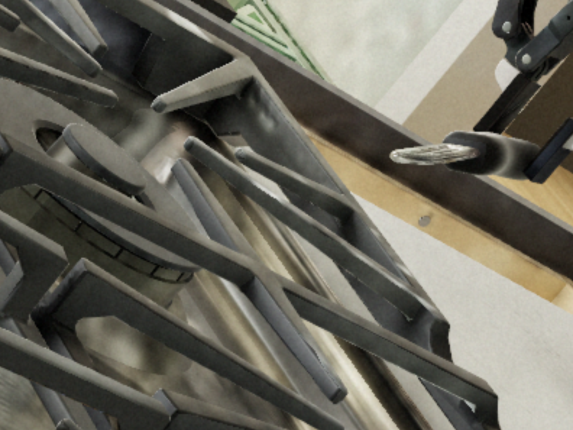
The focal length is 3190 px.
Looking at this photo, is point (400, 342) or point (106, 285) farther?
point (400, 342)

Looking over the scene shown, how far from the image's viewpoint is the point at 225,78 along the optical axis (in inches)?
54.49

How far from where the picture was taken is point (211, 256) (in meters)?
1.150

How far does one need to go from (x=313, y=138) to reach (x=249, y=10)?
0.473 m

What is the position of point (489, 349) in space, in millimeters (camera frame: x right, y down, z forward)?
(96, 64, 1513)

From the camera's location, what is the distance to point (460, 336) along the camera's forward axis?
1.496 meters

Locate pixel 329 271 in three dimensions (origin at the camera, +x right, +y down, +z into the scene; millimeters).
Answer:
(19, 25, 1430)

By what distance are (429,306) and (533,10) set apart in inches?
13.08

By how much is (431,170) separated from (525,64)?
1.631 ft

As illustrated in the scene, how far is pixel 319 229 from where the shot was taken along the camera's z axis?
1.281 meters

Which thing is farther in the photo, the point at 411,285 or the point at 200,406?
the point at 411,285

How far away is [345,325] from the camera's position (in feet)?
3.929

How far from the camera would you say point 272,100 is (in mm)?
1415

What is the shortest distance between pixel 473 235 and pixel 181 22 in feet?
2.319

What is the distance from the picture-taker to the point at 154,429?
968mm

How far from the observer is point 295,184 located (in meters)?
1.324

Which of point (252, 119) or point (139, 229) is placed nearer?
point (139, 229)
